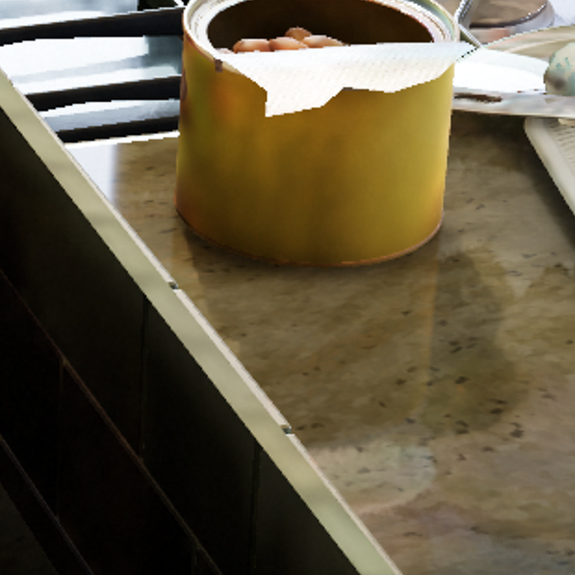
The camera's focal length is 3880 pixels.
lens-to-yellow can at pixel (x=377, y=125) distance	45.5 in
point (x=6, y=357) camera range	40.5 in
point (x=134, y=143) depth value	49.0 in
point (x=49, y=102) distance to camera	60.7 in
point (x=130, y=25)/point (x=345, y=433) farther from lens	point (x=130, y=25)
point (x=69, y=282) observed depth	38.1 in
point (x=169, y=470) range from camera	36.0 in
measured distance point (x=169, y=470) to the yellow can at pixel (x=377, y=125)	10.4 in
